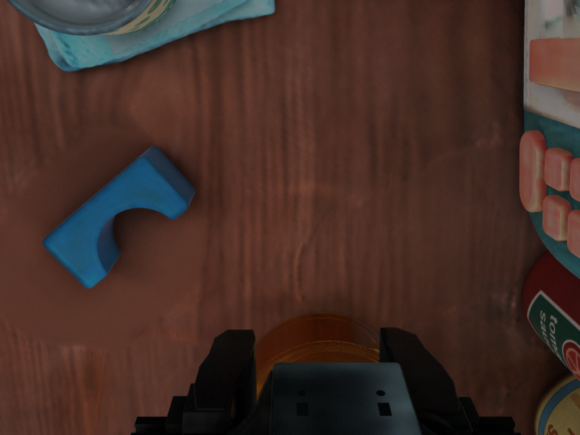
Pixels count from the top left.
my fingertips and the orange pot at (x=302, y=328), less than 80 mm apart? Reply YES or NO.
=> NO
Give the along-axis distance from the fingertip plane to the blue arch block at (x=89, y=248). (in mm)
=> 83
Checking alignment with the blue arch block at (x=89, y=248): does the arm go left or right?
=> left
